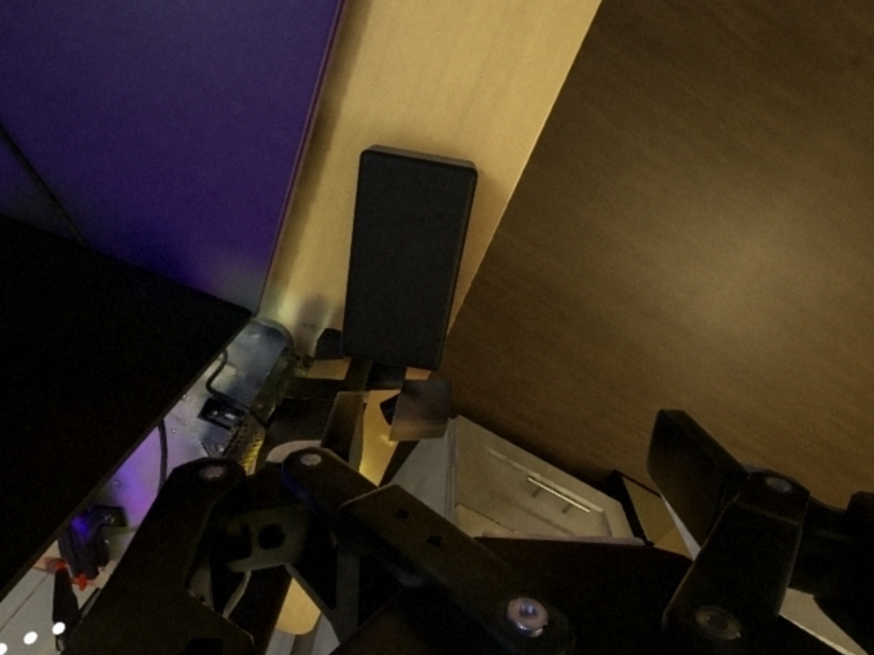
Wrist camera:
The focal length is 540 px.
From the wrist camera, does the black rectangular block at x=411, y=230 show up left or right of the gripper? Left.
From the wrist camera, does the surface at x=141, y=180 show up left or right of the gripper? Left.
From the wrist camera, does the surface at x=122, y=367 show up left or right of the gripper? Left.
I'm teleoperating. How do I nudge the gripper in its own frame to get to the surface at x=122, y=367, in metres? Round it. Left by 0.19 m, down by 0.03 m and forward by 0.12 m.
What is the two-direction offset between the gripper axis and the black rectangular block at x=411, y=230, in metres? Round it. Left by 0.03 m and up by 0.03 m.
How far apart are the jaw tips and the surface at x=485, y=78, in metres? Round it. 0.27 m.
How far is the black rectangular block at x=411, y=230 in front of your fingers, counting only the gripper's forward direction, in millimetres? 199 mm.
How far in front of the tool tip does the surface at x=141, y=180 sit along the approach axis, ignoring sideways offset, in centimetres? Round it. 23 cm.
